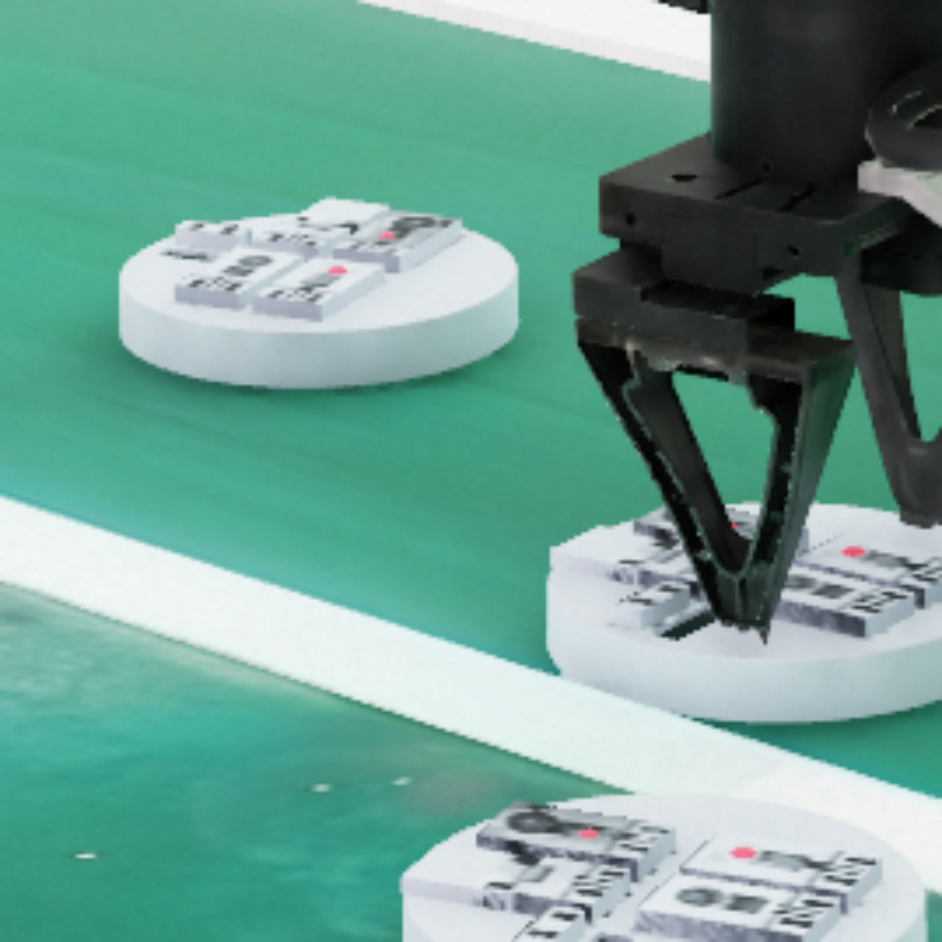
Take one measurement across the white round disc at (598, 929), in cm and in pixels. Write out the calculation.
Real size ≈ 10.4 cm
Opposite edges: (403, 929), (923, 929)
Size in the image = 923 − 403 = 520 px
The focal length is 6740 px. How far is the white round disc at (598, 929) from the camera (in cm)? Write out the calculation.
Depth = focal length × real size / size in the image = 6740 × 10.4 / 520 = 134.8 cm
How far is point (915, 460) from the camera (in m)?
1.56
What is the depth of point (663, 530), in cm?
157.0
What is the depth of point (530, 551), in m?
1.62
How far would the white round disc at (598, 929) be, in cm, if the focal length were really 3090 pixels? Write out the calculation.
Depth = focal length × real size / size in the image = 3090 × 10.4 / 520 = 61.8 cm
